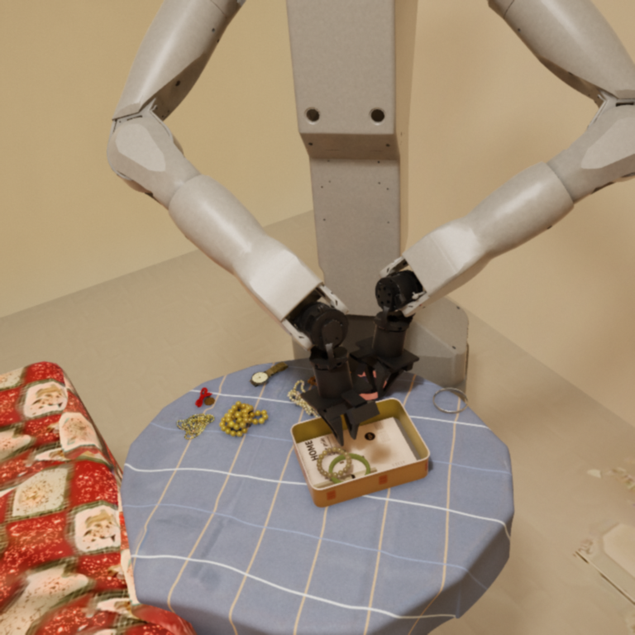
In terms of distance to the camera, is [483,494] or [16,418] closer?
[483,494]

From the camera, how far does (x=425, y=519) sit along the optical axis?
1.08 meters

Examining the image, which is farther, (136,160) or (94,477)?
(94,477)

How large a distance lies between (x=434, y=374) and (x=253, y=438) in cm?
75.7

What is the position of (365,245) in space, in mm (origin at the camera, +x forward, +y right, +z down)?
(1471, 102, -155)

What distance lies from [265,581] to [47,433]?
54.4cm

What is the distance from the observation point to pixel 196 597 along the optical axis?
3.226ft

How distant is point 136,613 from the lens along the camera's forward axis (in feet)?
3.23

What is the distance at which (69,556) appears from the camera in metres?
1.06

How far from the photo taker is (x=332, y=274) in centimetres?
153.5

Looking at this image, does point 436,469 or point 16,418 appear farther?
point 16,418

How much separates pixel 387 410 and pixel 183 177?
21.42 inches

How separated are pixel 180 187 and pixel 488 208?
1.650 feet

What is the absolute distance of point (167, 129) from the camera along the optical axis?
1.15 metres

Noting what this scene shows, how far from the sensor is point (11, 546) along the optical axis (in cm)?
108.3

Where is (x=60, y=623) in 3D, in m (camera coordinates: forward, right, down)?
(0.967, -0.362, 0.430)

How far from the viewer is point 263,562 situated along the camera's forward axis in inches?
40.79
